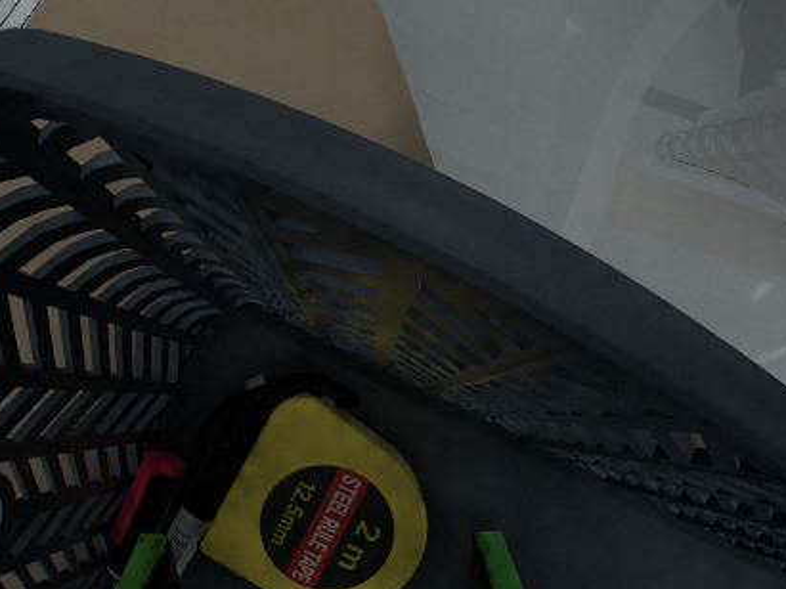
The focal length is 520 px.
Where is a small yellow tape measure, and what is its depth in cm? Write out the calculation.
Location: (314, 526)
Edges: (228, 493), (420, 493)
Apparent span = 420 − 228 = 192 px
True span ≈ 5.4 cm
Distance from the camera = focal length × true span ÷ apparent span = 520 × 5.4 ÷ 192 = 14.6 cm
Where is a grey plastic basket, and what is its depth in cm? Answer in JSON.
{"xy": [412, 276], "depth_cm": 4.7}
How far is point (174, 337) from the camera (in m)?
0.143
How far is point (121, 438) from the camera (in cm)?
13.7
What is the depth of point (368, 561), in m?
0.139
